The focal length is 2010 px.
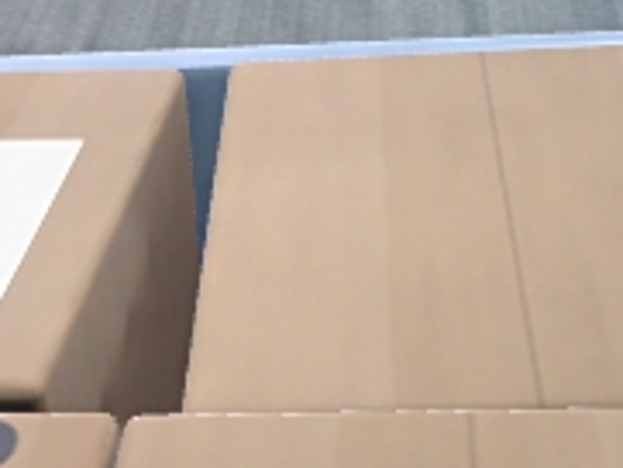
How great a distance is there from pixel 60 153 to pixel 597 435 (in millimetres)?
225

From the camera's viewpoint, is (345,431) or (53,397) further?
(53,397)

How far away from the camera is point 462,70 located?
64.5 cm

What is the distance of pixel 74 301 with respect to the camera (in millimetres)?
519

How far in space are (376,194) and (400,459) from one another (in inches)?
5.73

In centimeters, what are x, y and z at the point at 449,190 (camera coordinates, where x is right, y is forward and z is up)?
(3.8, 56.5, 1.2)

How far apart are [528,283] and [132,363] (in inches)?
5.09

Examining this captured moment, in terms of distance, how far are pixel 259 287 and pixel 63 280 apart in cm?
5.3

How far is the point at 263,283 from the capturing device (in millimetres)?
521

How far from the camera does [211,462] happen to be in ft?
1.43

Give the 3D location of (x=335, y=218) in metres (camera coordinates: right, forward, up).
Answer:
(0.007, 0.553, 0.004)

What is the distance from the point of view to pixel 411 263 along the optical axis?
52.7cm

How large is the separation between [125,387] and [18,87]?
12.9 centimetres

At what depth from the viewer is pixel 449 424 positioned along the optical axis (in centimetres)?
44.4

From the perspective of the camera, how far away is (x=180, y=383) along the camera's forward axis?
65.8cm

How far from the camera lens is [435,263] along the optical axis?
52.6 cm

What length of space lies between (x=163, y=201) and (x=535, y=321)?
168 mm

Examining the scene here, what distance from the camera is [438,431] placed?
44.2 cm

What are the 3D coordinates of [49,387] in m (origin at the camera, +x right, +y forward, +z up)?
(-0.064, 0.488, -0.037)

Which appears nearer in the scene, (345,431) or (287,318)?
(345,431)
